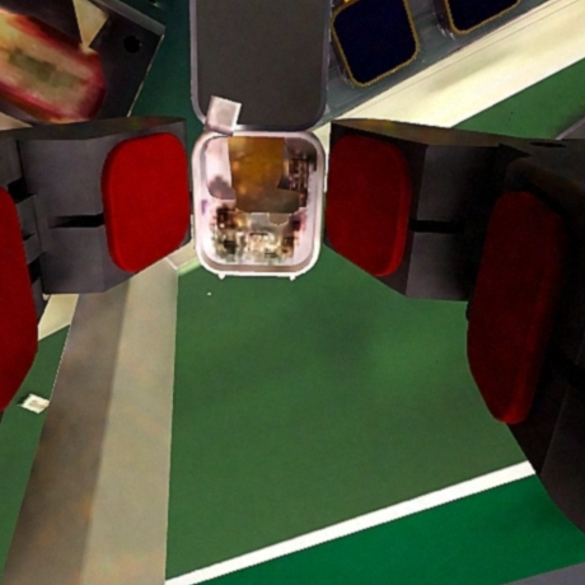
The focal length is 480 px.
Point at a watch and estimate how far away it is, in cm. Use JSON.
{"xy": [280, 60], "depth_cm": 12.3}
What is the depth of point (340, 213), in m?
0.124
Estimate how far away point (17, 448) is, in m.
0.427
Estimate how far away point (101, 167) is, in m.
0.102
